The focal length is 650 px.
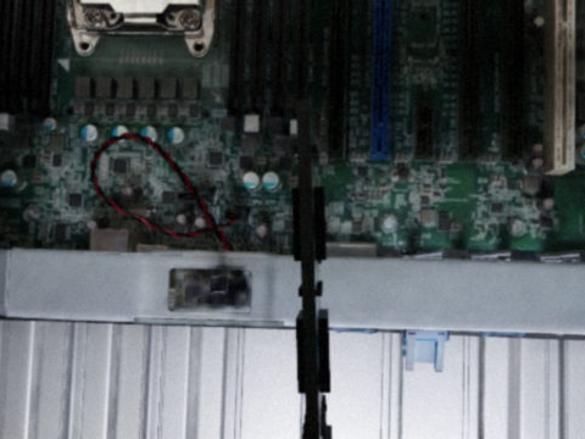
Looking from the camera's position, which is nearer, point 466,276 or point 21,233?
point 466,276

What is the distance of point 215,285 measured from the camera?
153 mm

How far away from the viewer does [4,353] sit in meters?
0.348

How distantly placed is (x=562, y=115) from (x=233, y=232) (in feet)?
0.528

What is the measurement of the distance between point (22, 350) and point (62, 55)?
149 mm

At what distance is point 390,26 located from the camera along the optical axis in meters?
0.301

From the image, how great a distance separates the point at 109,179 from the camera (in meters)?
0.317

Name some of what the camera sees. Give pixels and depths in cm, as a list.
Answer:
- ram module (315, 411): 6.5 cm

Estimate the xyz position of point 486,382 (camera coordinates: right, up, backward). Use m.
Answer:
(0.095, -0.079, -0.316)

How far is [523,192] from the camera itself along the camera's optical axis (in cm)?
30.2

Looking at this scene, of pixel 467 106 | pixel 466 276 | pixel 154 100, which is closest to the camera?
pixel 466 276

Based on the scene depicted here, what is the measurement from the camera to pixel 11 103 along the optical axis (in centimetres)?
30.9

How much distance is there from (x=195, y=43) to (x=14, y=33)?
3.59 inches

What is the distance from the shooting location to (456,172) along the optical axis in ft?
1.001

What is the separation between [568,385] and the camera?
12.31 inches

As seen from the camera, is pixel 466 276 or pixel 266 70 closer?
pixel 466 276

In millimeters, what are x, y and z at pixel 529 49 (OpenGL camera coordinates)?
(113, 81, -307)

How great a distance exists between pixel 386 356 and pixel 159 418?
0.122 metres
